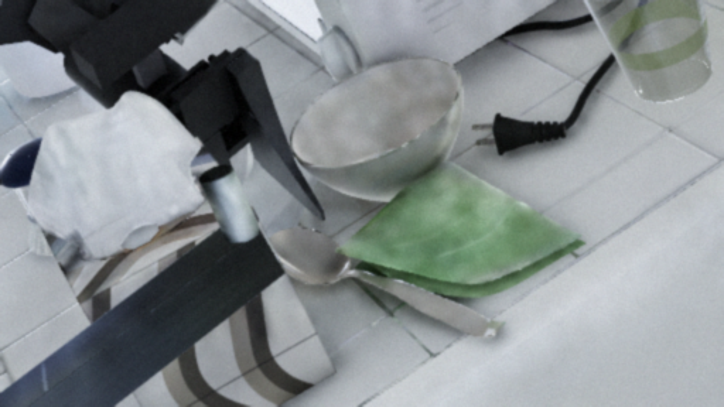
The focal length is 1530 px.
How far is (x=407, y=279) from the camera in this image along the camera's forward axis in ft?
3.145

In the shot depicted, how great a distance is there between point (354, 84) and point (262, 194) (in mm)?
110

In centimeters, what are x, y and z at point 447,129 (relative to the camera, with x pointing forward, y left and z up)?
(100.8, -5.6, 4.9)

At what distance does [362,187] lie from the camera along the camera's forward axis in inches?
39.93

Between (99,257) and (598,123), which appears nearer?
(99,257)

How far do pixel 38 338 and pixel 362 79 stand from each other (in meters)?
0.297

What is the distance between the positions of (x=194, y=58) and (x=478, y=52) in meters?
0.307

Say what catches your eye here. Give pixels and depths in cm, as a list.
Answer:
- metal spoon (310,256): 102.7 cm
- white crumpled sheet (130,190): 86.5 cm
- green cloth (478,229): 96.4 cm
- beige bowl (393,146): 109.6 cm
- black power cord (521,136): 103.8 cm

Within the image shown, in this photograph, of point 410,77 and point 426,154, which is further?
point 410,77

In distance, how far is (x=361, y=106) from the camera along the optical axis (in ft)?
3.606

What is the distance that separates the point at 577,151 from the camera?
1019 millimetres

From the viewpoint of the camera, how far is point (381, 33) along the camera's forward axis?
109.1 cm

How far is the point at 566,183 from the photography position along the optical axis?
3.266 feet

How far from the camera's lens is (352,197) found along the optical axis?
1082 mm

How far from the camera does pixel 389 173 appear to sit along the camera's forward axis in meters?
1.002

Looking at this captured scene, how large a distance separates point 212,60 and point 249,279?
0.417m

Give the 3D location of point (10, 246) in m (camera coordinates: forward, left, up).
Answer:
(1.219, 0.281, -0.034)
